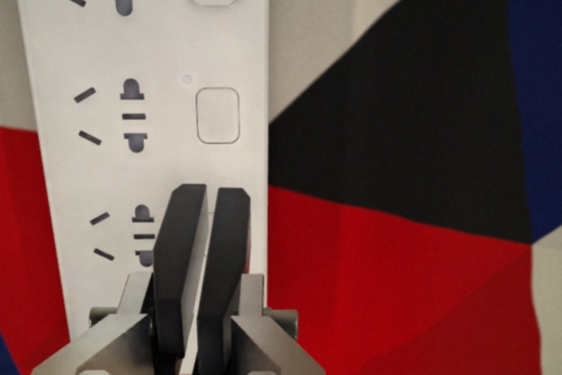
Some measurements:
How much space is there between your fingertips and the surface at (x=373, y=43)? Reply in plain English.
The gap between the jaw tips and the surface at (x=373, y=43) is about 3.2 inches.
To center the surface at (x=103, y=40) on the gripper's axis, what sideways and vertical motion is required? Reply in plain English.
In the gripper frame, pointing the fingers straight at the surface at (x=103, y=40) calls for a shift of 1.2 inches to the left and 1.7 inches up.
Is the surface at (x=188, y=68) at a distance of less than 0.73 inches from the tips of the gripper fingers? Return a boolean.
False
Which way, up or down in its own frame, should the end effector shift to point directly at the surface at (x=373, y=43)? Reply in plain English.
In gripper coordinates, pointing straight at the surface at (x=373, y=43) requires the gripper to move up.
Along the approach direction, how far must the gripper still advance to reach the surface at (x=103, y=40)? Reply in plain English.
In the gripper's forward direction, the gap from the tips to the surface at (x=103, y=40) measures 1.0 inches.
